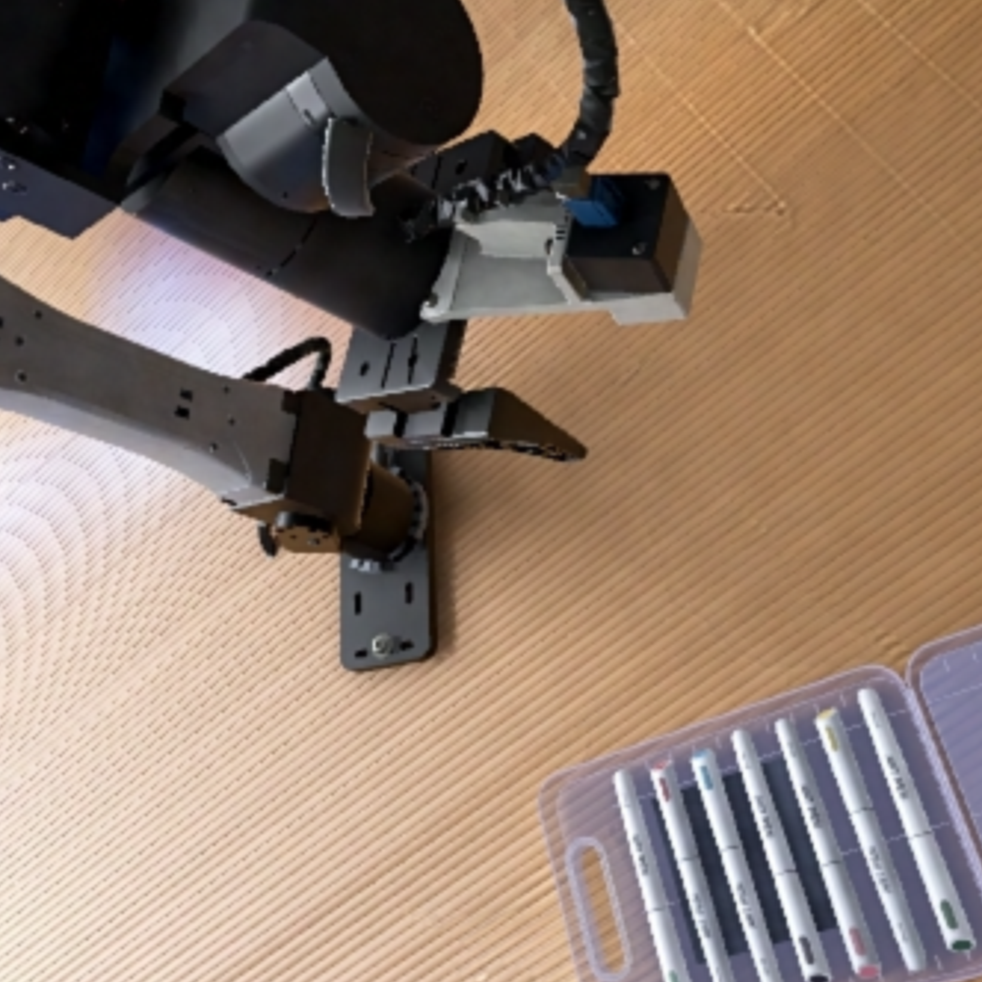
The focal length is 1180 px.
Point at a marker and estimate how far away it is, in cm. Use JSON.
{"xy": [640, 844], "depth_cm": 64.7}
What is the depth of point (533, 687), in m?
0.723
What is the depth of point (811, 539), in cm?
66.5
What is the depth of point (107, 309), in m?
1.032
